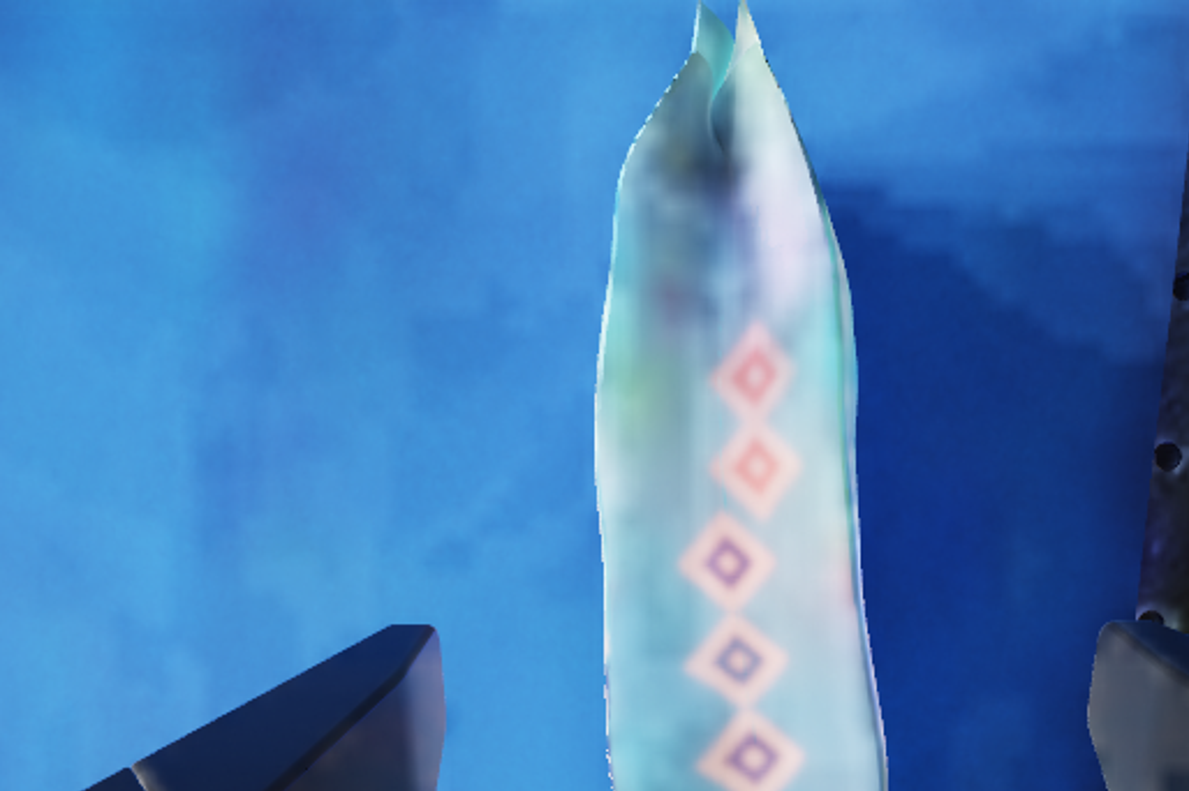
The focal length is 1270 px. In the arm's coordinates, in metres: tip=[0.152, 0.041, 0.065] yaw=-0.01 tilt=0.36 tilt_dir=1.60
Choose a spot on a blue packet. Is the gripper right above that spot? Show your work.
Blue packet: pixel (764, 607)
Going straight down, the gripper lands at: (742, 632)
Error right in the image: about 0.003 m
Error up in the image: about 0.003 m
Image right, in the arm's axes = (cos(yaw), sin(yaw)) = (cos(-0.01), sin(-0.01)) = (1.000, -0.010)
Image up, in the arm's axes = (-sin(yaw), cos(yaw)) = (0.010, 1.000)
Move = error right * image right + error up * image up = 0.003 * (1.000, -0.010) + 0.003 * (0.010, 1.000) = (0.003, 0.003) m
Target = tip + move = (0.152, 0.041) + (0.003, 0.003) = (0.155, 0.044) m
Length of the move = sqrt(0.003^2 + 0.003^2) = 0.004 m
Lined up (within 0.02 m)? 0.004 < 0.02, so yes
